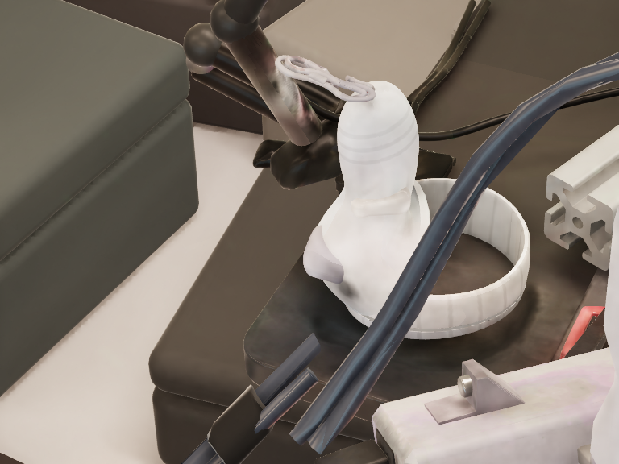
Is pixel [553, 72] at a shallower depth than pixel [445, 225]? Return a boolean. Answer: false
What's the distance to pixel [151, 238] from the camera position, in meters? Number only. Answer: 2.09
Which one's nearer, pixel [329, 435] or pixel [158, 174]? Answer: pixel [329, 435]
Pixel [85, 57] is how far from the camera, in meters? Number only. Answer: 2.00
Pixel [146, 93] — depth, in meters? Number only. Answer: 1.98
